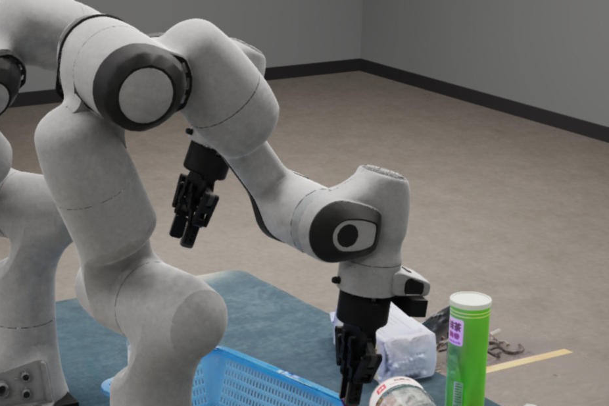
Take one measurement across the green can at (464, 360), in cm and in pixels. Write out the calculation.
Physical span ~ 6.5 cm
Endpoints: (447, 360), (486, 362)
Span in the image = sqrt((486 - 447)**2 + (362 - 360)**2) = 39 px
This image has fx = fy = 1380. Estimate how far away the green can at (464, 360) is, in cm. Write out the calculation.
Depth = focal length * physical span / span in the image = 1380 * 6.5 / 39 = 230.0 cm
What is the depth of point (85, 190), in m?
1.669
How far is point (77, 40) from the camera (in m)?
1.666
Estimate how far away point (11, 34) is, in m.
1.952
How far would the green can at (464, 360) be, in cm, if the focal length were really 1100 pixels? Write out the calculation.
Depth = focal length * physical span / span in the image = 1100 * 6.5 / 39 = 183.3 cm
